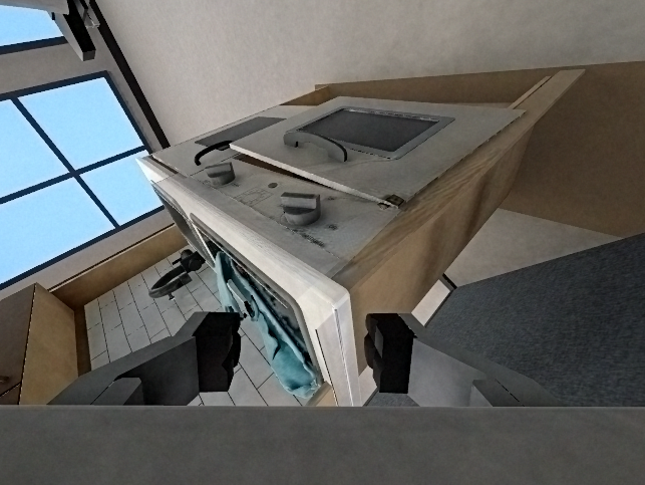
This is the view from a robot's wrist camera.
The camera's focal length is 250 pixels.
farther from viewpoint the point at x=634, y=254 vs the light blue cloth at x=289, y=357	the point at x=634, y=254
the gray stove knob at x=298, y=213 depth value	23.7 cm
the point at x=567, y=350 depth value	46.6 cm
